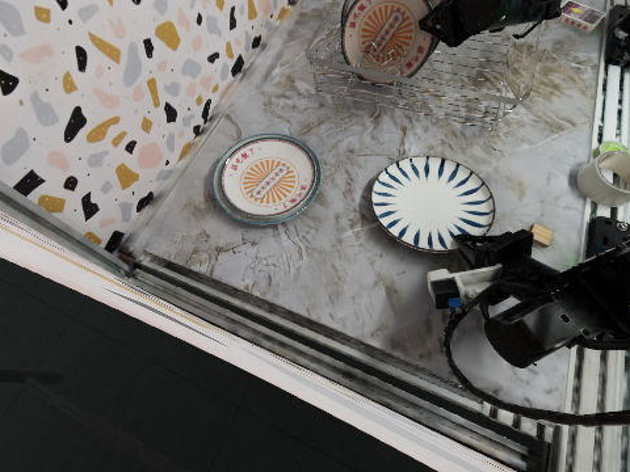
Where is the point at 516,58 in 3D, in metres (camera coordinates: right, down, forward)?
(0.447, -0.398, 0.763)

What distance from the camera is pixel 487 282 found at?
1.494 ft

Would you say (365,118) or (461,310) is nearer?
(461,310)

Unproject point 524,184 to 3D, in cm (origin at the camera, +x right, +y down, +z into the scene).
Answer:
(37.7, -9.4, 62.0)

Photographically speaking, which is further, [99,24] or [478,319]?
[478,319]

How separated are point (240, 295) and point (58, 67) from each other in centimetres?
40.7

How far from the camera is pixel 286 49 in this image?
0.797 meters

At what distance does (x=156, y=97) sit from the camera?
0.557 metres

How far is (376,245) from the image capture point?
1.863 ft

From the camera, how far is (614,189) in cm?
56.3

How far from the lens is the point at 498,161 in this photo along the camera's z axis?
0.642 m

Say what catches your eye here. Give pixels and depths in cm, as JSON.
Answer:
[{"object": "purple card box", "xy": [582, 15], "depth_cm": 79.3}, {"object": "white plate", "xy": [286, 173], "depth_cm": 61.7}, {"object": "beige tape roll", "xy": [601, 192], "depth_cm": 58.1}, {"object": "silver wire dish rack", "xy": [335, 64], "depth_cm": 60.8}]

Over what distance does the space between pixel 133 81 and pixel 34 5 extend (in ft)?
0.527

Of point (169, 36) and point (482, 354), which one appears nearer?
point (482, 354)

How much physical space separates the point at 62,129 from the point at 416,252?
21.99 inches

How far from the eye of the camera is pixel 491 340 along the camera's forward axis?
0.402m

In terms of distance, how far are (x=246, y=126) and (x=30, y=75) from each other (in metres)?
0.385

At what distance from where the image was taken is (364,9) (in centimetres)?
63.7
